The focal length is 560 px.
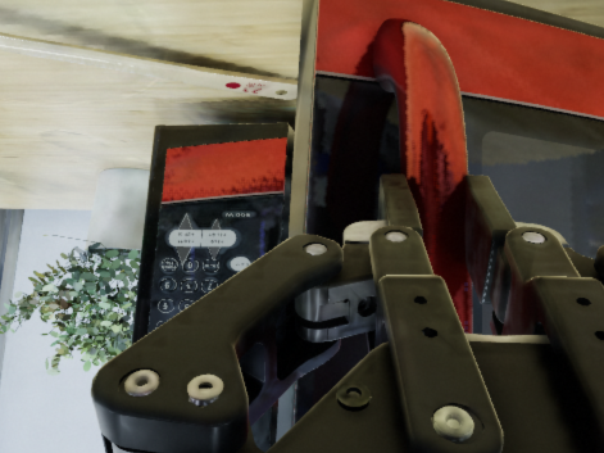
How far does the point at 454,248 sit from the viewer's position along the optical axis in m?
0.16

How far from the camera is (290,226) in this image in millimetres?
210

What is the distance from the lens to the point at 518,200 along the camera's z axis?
218 millimetres

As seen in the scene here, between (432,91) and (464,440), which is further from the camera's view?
(432,91)

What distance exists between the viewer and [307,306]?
12.2 cm

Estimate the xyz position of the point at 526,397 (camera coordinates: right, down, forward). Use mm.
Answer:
(34, 26, 85)

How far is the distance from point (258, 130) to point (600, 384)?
34.4 centimetres

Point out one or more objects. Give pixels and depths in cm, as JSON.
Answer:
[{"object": "beige ladle", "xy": [205, 76], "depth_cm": 35.8}]

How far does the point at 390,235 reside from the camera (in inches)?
4.92

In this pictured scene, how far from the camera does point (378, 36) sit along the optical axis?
8.06 inches

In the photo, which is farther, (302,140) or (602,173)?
(602,173)

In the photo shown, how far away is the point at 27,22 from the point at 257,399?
308 mm

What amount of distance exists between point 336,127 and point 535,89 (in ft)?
0.31

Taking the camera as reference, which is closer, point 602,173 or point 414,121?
point 414,121

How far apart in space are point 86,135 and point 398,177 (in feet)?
1.41

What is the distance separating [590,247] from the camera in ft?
0.74

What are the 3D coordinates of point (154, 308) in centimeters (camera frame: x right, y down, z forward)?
(-10.2, 5.7, 39.5)

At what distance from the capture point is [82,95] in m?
0.43
